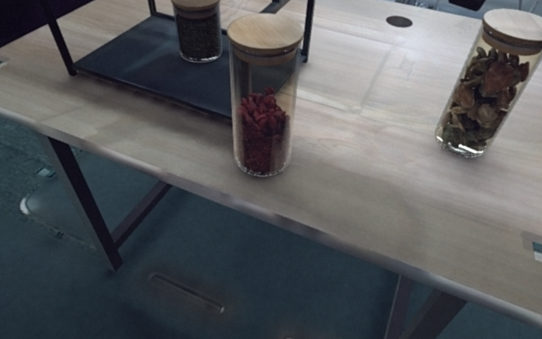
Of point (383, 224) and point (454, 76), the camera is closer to point (383, 224).
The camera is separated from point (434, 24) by seventy-two centimetres.
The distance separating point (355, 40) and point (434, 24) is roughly eighteen centimetres.
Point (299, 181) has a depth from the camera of forty-three centimetres.
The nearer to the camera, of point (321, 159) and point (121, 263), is point (321, 159).
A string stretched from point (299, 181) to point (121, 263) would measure seventy-three centimetres.
